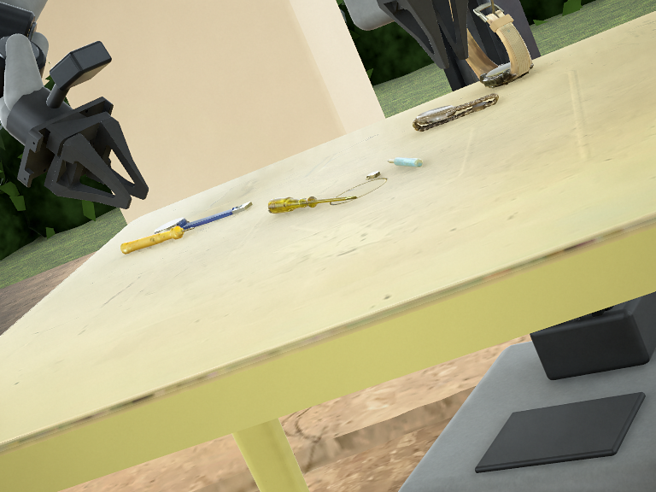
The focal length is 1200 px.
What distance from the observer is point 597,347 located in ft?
5.537

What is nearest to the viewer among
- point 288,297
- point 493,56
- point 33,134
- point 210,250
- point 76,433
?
point 76,433

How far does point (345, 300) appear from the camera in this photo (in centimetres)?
68.7

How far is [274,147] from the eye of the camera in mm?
2682

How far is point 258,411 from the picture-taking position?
666mm

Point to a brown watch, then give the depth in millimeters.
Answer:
(432, 118), 1099 millimeters

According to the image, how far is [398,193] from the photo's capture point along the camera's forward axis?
90.2 cm

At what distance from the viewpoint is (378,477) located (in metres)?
2.141

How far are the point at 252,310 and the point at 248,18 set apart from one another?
1.930 meters

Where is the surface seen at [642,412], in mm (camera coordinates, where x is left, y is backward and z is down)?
(-403, -1533, 214)

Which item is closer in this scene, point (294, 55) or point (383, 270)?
point (383, 270)

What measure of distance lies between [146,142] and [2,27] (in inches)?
60.25

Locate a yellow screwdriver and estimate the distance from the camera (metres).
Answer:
(281, 205), 1.010 metres

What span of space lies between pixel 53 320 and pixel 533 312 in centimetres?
50.6

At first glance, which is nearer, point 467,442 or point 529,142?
point 529,142

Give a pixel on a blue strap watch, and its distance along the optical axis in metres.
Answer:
(184, 220), 1.157 metres

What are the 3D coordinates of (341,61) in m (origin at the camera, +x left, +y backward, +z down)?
(-0.032, -2.869, -0.441)

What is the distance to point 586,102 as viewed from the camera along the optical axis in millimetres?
930

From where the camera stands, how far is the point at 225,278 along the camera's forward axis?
34.41 inches

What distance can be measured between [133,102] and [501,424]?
1359mm
